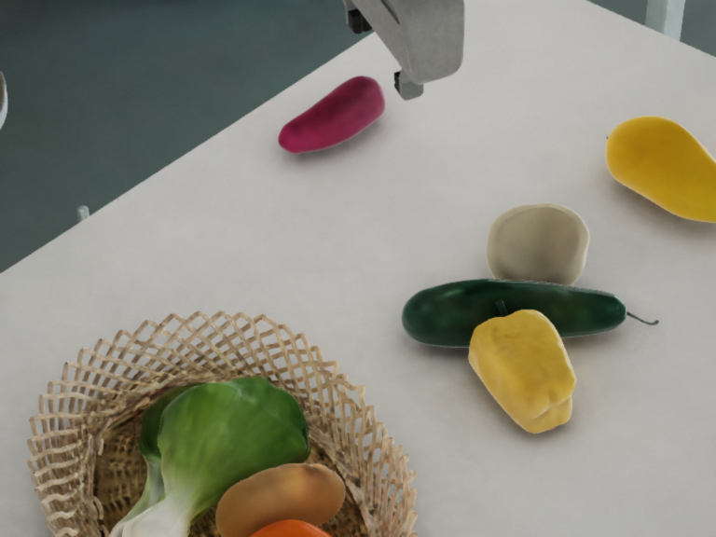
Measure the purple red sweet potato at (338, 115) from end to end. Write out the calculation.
Physical span ≈ 10.2 cm
Endpoints: (289, 152), (381, 85)
Apparent span = sqrt((381 - 289)^2 + (152 - 85)^2) = 114 px
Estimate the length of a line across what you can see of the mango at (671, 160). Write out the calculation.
Physical span ≈ 6.3 cm
Endpoints: (649, 199), (689, 132)
Apparent span = sqrt((689 - 649)^2 + (199 - 132)^2) = 78 px
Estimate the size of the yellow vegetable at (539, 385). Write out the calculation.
Physical span ≈ 9.3 cm
Endpoints: (493, 318), (565, 422)
Apparent span = sqrt((565 - 493)^2 + (422 - 318)^2) = 126 px
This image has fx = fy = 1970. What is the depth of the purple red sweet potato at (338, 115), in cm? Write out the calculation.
Distance from the camera = focal length * physical span / apparent span = 1970 * 10.2 / 114 = 176.3 cm
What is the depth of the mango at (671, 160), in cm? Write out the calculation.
Distance from the camera = focal length * physical span / apparent span = 1970 * 6.3 / 78 = 159.1 cm
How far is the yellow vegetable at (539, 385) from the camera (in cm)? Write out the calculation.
Distance from the camera = focal length * physical span / apparent span = 1970 * 9.3 / 126 = 145.4 cm
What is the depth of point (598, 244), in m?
1.592
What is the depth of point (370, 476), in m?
1.344
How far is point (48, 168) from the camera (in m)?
2.887
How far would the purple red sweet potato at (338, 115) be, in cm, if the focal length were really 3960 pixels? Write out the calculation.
Distance from the camera = focal length * physical span / apparent span = 3960 * 10.2 / 114 = 354.3 cm
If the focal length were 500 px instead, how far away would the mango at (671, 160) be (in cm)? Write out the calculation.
Distance from the camera = focal length * physical span / apparent span = 500 * 6.3 / 78 = 40.4 cm
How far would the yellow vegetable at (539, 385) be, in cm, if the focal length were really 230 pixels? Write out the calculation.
Distance from the camera = focal length * physical span / apparent span = 230 * 9.3 / 126 = 17.0 cm
